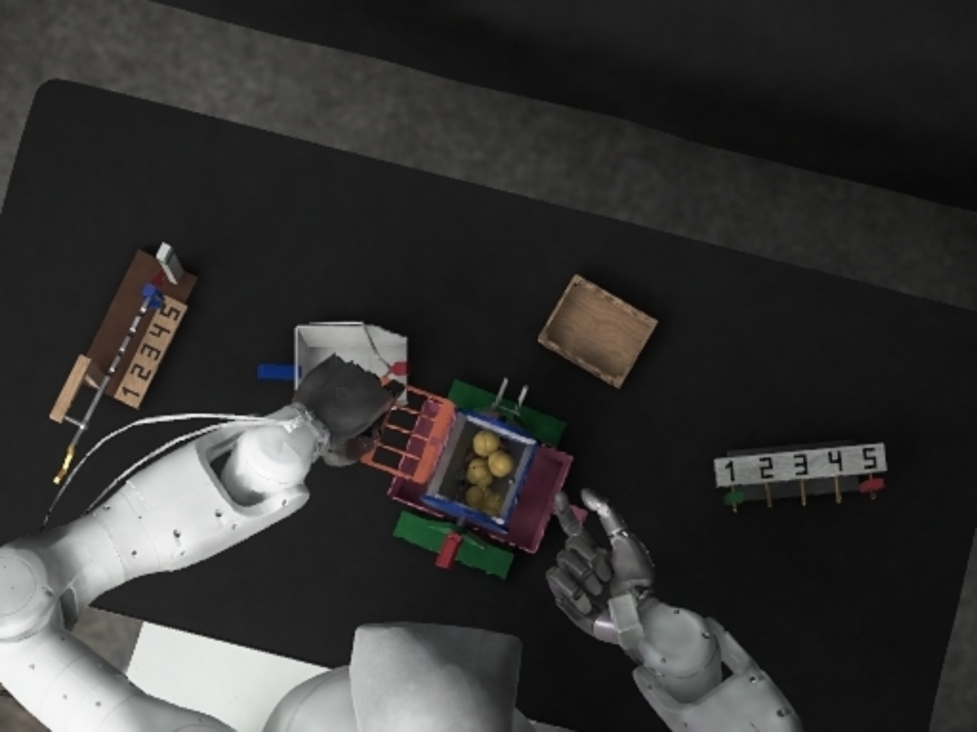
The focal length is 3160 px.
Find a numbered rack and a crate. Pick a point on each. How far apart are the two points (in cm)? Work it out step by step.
Numbered rack: pixel (829, 462), depth ≈ 363.7 cm
Crate: pixel (598, 317), depth ≈ 373.0 cm
Offset across the image ≈ 31.2 cm
Depth offset = 373.0 - 363.7 = 9.3 cm
Straight-line distance = √(offset across the image² + depth offset²) = √(31.2² + 9.3²) = 32.6 cm
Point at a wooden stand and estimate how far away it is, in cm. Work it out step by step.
Pixel: (138, 342)
Edges: (58, 481), (173, 252)
Size in pixels = √((173 - 58)² + (481 - 252)²) = 256 px
True size ≈ 29.0 cm
Distance from the camera = focal length × true size / size in pixels = 3160 × 29.0 / 256 = 358.0 cm
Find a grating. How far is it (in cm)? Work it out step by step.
Pixel: (432, 450)
Edges: (392, 472), (423, 390)
Size in pixels = √((423 - 392)² + (472 - 390)²) = 88 px
True size ≈ 9.8 cm
Distance from the camera = focal length × true size / size in pixels = 3160 × 9.8 / 88 = 351.9 cm
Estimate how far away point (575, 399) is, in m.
3.72
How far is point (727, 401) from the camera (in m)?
3.73
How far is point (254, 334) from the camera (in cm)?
372.6
